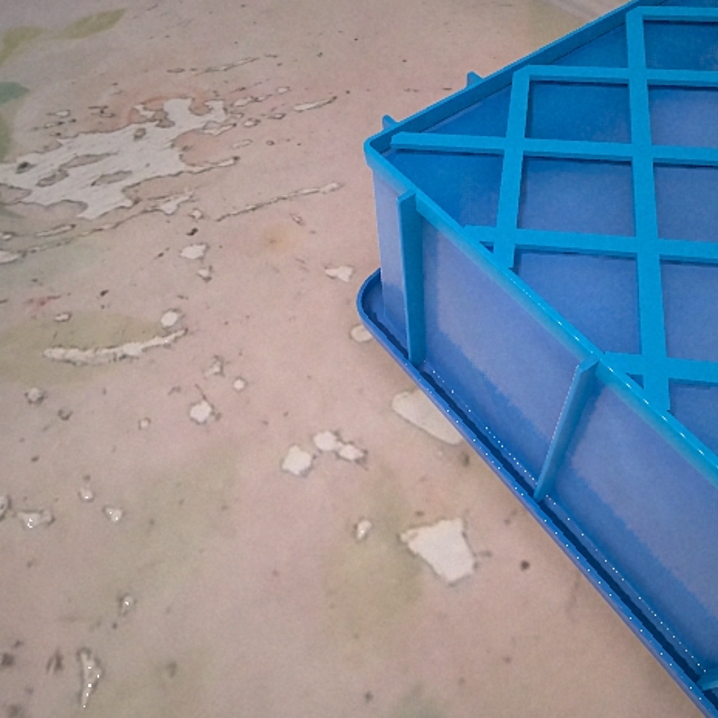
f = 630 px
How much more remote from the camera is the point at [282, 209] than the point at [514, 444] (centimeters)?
Approximately 6.0 cm.
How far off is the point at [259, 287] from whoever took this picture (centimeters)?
Approximately 19.0 cm.
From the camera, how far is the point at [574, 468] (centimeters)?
Approximately 12.4 cm.
